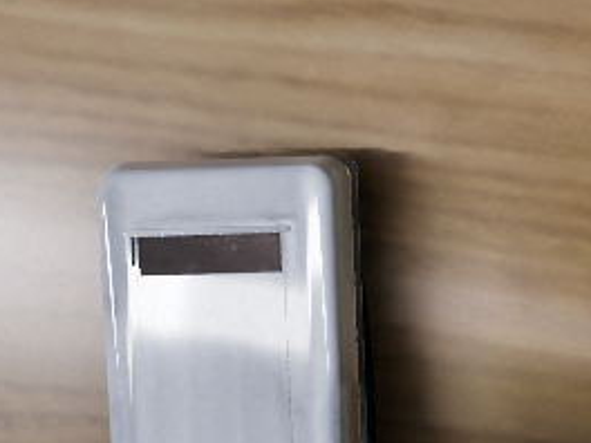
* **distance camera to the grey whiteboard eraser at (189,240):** 7.9 in
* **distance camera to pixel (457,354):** 8.7 in
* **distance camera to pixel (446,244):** 8.7 in
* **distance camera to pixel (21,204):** 9.5 in
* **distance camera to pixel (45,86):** 9.3 in
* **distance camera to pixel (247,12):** 8.9 in
